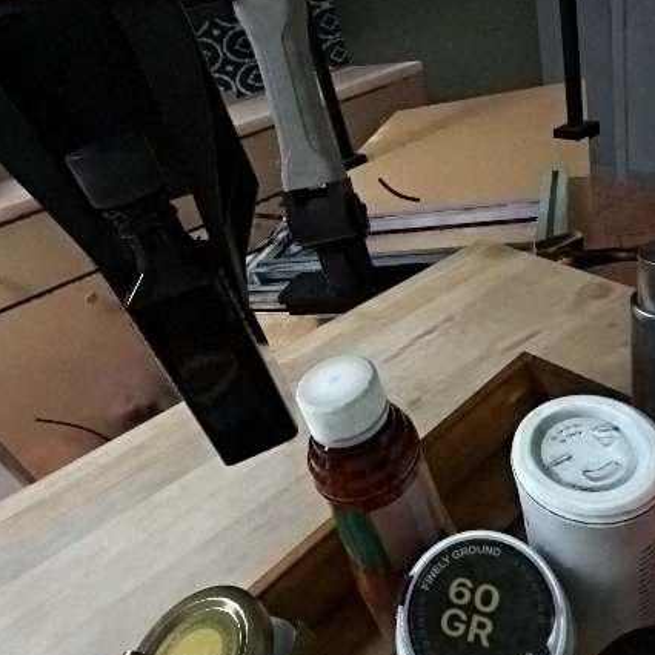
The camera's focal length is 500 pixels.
1. Give the depth of the black bottle @ (217,375) relative to the camera. In inches, please. Number only.
9.0
2. Work out which of the surface at (103,13) and the surface at (369,208) is closer to the camera.
surface at (103,13)
3. How much larger is the depth of the surface at (9,560) than that of the surface at (191,625)? In inches, please. Number only.
7.6
